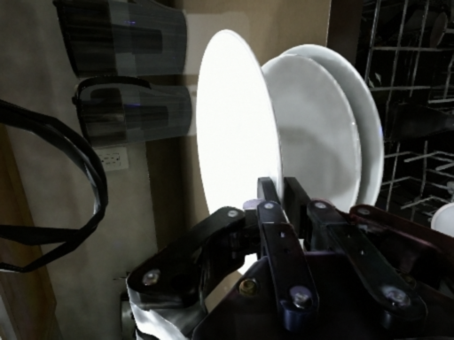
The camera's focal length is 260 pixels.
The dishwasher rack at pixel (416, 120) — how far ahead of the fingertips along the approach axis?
around 11.2 inches

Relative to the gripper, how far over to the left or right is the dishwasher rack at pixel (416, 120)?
11.4 inches to the right

